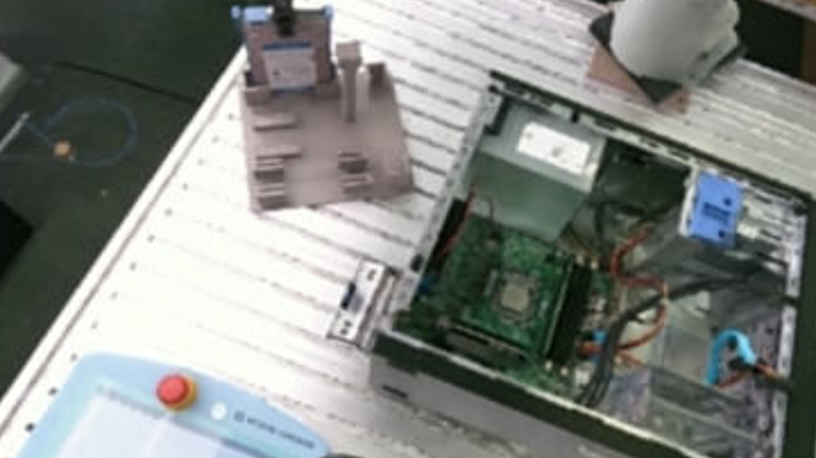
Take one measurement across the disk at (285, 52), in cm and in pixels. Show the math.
Physical size ≈ 10.4 cm
Edges: (247, 53), (330, 51)
Apparent size = √((330 - 247)² + (53 - 51)²) = 83 px
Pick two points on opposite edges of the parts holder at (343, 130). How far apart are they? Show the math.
Physical size ≈ 22.1 cm
Edges: (243, 134), (401, 114)
Apparent size = √((401 - 243)² + (134 - 114)²) = 159 px
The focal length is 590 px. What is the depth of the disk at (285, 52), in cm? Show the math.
Depth = focal length · physical size / apparent size = 590 · 10.4 / 83 = 73.9 cm
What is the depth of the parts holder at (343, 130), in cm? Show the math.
Depth = focal length · physical size / apparent size = 590 · 22.1 / 159 = 82.0 cm
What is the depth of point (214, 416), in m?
0.626
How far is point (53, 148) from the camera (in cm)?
156.3
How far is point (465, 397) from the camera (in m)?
0.577
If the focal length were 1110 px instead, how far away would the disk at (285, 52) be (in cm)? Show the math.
Depth = focal length · physical size / apparent size = 1110 · 10.4 / 83 = 139.1 cm
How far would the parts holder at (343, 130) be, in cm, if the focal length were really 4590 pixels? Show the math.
Depth = focal length · physical size / apparent size = 4590 · 22.1 / 159 = 638.0 cm
